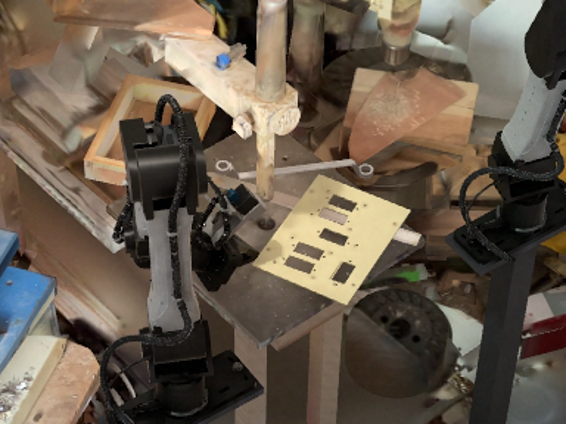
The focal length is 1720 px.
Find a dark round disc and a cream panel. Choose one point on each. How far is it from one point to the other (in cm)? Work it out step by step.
Dark round disc: at (385, 334), depth ≈ 288.5 cm
Cream panel: at (383, 215), depth ≈ 251.0 cm
Difference in the image plane ≈ 20.6 cm
Depth difference = 288.5 − 251.0 = 37.5 cm
Straight-line distance = √(difference in the image plane² + depth difference²) = √(20.6² + 37.5²) = 42.8 cm
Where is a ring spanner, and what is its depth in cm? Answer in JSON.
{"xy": [319, 167], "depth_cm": 258.3}
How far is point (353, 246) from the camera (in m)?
2.47
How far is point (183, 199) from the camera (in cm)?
205.2
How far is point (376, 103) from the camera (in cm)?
283.4
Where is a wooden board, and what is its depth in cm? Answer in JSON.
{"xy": [444, 124], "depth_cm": 280.3}
